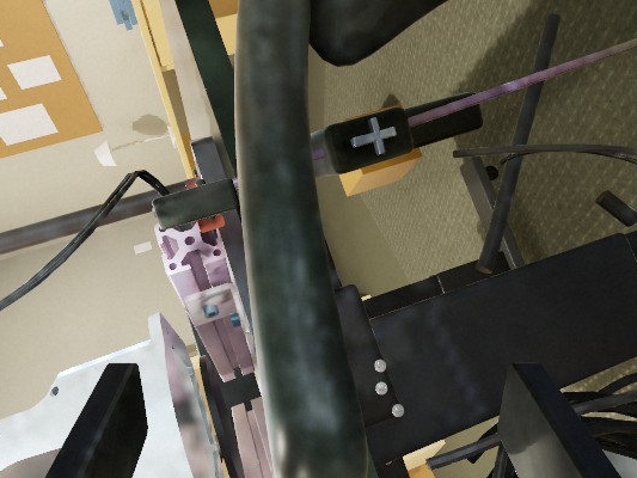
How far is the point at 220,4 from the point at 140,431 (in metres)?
1.05

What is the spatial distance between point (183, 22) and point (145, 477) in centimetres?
27.0

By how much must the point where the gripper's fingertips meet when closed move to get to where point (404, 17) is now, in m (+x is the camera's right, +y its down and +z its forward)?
(0.039, -0.137, 0.106)

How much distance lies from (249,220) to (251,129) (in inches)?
1.24

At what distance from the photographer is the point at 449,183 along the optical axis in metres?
1.58

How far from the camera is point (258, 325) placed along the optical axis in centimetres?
12.1

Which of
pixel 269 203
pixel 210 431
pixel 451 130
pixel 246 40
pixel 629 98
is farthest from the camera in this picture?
pixel 629 98

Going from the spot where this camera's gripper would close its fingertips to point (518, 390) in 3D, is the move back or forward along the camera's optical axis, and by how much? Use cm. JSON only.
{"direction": "back", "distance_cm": 2.0}

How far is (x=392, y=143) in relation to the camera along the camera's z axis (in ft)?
0.74

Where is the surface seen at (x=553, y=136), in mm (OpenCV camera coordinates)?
(500, -217, 1096)

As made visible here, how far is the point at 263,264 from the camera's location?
124mm

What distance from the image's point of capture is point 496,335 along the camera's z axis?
12.55 inches

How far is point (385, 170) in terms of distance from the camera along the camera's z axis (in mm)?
1700

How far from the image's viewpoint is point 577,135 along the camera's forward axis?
103.2cm

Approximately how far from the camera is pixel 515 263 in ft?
3.97

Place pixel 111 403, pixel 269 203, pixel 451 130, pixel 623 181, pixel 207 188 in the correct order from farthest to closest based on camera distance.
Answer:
1. pixel 623 181
2. pixel 451 130
3. pixel 207 188
4. pixel 269 203
5. pixel 111 403

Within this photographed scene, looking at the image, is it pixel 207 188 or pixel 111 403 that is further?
pixel 207 188

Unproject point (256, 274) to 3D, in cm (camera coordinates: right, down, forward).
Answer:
(-1.6, 0.9, 12.6)

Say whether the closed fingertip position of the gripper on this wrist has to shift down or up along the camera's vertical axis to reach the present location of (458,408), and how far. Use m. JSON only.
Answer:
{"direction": "down", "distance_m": 0.069}

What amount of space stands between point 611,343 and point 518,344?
64 millimetres

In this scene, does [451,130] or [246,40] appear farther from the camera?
[451,130]

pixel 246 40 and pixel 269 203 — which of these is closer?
pixel 269 203

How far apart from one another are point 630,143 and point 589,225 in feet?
0.69

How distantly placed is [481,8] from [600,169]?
470 millimetres

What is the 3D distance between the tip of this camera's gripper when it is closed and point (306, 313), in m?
0.03

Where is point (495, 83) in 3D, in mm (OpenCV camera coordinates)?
(421, -372, 1223)

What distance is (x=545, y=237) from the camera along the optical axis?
1.23m
